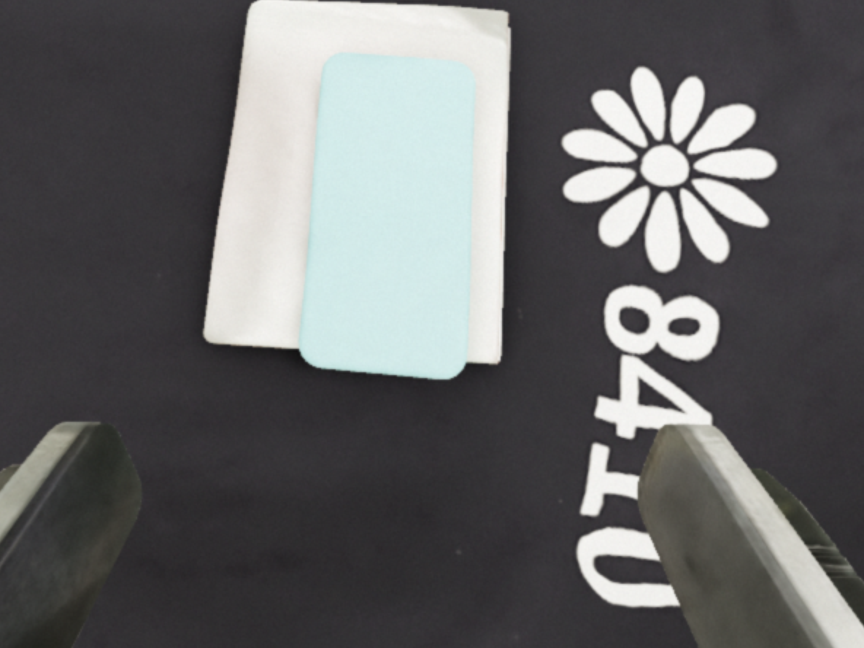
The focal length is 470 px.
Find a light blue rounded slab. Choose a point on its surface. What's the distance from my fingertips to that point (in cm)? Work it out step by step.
Where the fingertips would meet: at (391, 397), depth ≈ 8.9 cm
Light blue rounded slab: at (402, 142), depth ≈ 20.7 cm
Forward = object depth − fingertip depth = 20.7 − 8.9 = 11.8 cm
Right of the fingertips ≈ 0.1 cm
Down from the fingertips ≈ -8.1 cm
Total distance = √(forward² + right² + down²) = √(11.8² + 0.1² + (-8.1)²) = 14.3 cm
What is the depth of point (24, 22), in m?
0.260
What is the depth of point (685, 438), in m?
0.067
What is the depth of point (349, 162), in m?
0.205
